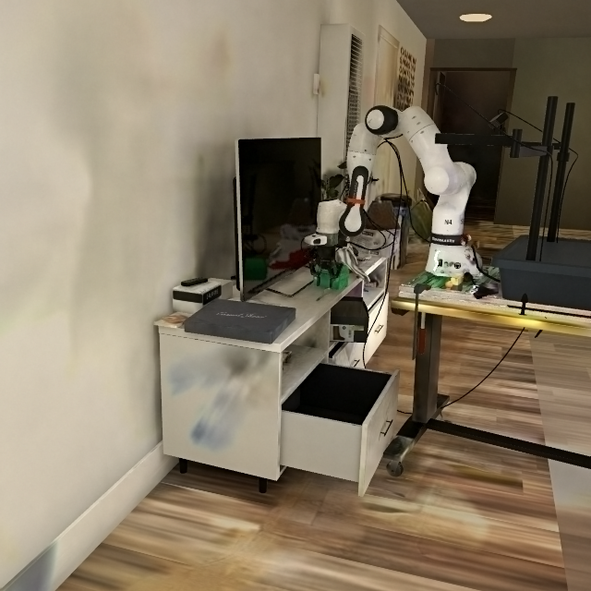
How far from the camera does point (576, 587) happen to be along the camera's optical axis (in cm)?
177.1

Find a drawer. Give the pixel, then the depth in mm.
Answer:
[349, 432], 1947 mm

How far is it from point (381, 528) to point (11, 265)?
4.583 feet

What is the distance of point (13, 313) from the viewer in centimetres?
146.5

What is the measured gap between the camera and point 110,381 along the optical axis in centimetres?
189.4

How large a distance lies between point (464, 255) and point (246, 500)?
3.789 feet

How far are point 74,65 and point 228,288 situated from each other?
1.056 m

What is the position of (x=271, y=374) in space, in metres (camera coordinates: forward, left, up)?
(1.965, 0.076, -0.255)

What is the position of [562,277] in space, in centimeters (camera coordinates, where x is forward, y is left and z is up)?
(180.0, -79.0, 5.3)

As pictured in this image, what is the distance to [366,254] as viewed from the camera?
3.280m

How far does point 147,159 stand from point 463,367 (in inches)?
86.13

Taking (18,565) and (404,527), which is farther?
(404,527)

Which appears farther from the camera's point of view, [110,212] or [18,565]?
[110,212]

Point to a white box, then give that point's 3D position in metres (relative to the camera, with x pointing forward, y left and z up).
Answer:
(188, 304), at (2.172, 0.380, -0.031)

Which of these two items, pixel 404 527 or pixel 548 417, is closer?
pixel 404 527

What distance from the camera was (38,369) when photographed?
157.2 centimetres

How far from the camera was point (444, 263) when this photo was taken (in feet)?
7.033

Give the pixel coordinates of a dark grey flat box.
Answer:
(235,326)

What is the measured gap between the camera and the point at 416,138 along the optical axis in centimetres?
214.7

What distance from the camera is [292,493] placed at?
219.4 cm
